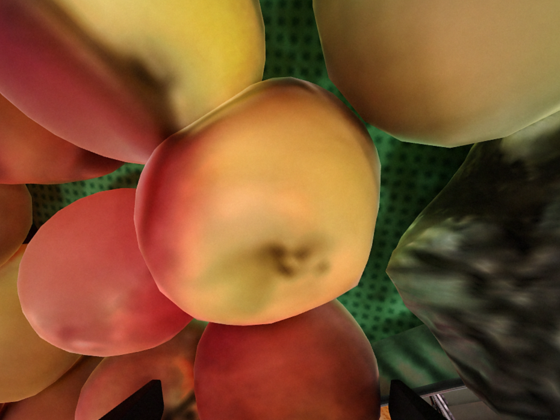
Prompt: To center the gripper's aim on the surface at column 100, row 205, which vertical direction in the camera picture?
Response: It has to go up to point at the surface at column 100, row 205.

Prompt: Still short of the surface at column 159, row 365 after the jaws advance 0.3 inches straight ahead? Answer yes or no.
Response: yes

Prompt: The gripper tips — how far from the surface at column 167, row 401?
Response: Roughly 2 inches.

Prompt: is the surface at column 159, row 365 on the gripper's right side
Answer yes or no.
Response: no

